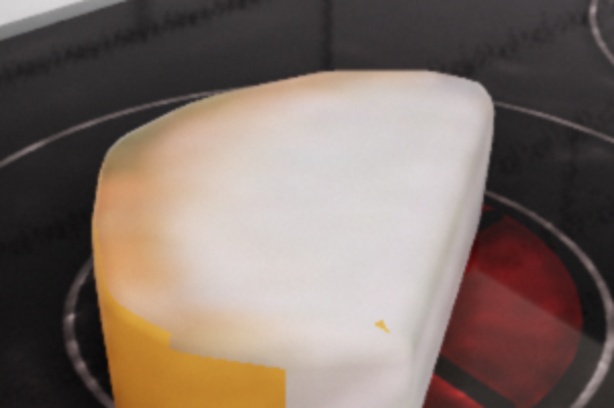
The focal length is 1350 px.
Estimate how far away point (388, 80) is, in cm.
16.1
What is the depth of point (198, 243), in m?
0.131
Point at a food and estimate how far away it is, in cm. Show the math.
Position in the image: (321, 188)
Endpoints: (91, 244), (454, 300)
Size in the image = sqrt((454 - 91)^2 + (300 - 244)^2) = 367 px
True size: about 3.6 cm
Distance from the camera = focal length * true size / size in the image = 1350 * 3.6 / 367 = 13.2 cm
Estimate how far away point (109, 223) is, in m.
0.133
